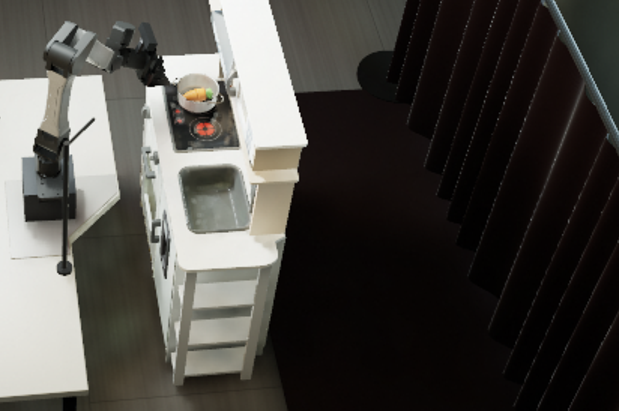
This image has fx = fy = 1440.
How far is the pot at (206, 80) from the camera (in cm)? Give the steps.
Physical size ≈ 12.6 cm
Edges: (179, 98), (219, 85)
Size in pixels = √((219 - 179)² + (98 - 85)²) = 42 px
Depth = focal length × physical size / size in pixels = 1440 × 12.6 / 42 = 432.0 cm
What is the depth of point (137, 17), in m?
5.19
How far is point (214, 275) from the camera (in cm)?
389.6
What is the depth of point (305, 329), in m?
4.28
